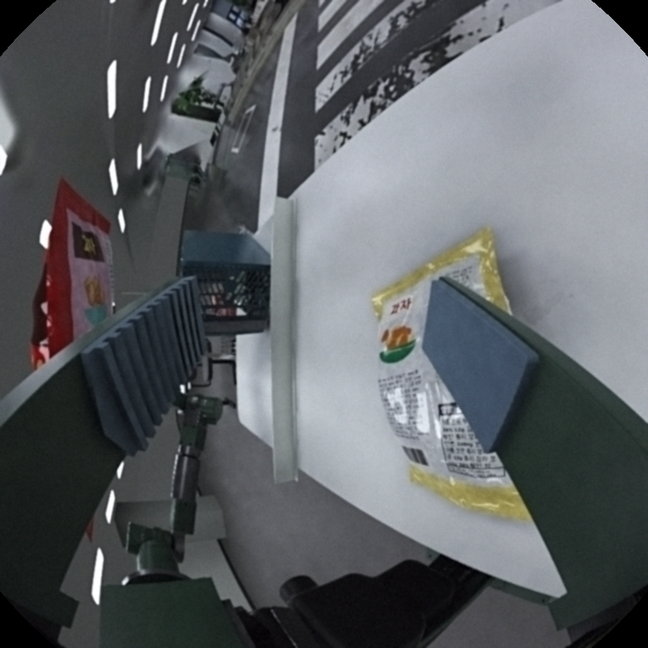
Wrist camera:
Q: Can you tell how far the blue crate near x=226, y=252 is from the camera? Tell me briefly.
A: 61.8 cm or so.
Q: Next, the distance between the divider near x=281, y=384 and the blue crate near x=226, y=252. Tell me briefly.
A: Around 31.9 cm.
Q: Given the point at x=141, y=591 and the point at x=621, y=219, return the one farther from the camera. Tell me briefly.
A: The point at x=141, y=591 sits farther back.
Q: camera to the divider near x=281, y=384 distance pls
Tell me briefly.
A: About 54.3 cm from the camera.
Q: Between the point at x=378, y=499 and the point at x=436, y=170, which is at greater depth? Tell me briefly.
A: It's the point at x=378, y=499.
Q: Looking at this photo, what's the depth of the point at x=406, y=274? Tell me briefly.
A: Roughly 31.9 cm.
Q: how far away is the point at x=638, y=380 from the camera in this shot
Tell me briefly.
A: Roughly 11.3 cm from the viewpoint.
